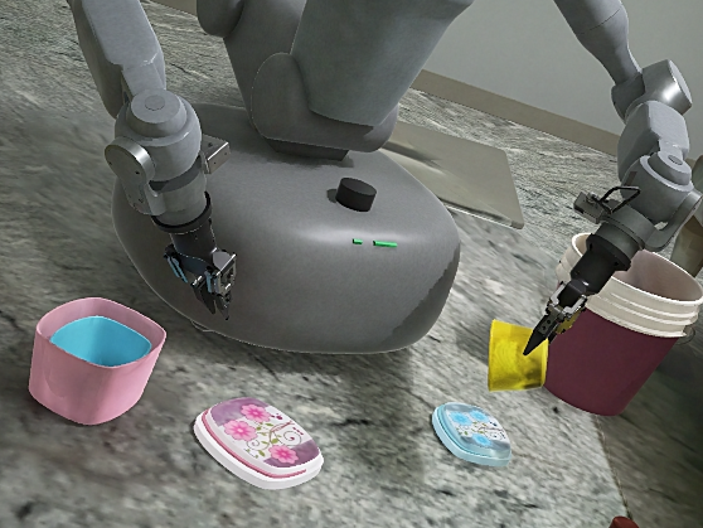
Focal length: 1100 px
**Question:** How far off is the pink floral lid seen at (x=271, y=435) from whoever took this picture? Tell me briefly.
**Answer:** Roughly 1.52 m from the viewpoint.

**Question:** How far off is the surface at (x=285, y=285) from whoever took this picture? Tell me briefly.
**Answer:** Roughly 1.64 m from the viewpoint.

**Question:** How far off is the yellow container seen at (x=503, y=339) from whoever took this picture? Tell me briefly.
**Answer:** Roughly 1.50 m from the viewpoint.

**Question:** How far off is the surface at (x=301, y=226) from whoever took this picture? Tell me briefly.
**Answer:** Roughly 1.63 m from the viewpoint.

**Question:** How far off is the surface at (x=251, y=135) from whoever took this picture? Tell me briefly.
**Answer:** Roughly 1.87 m from the viewpoint.

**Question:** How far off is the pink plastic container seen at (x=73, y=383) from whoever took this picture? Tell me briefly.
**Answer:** Roughly 1.41 m from the viewpoint.

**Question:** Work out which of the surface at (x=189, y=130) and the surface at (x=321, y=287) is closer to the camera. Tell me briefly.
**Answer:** That's the surface at (x=189, y=130).

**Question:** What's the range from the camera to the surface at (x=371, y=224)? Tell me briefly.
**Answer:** The camera is 1.70 m from the surface at (x=371, y=224).

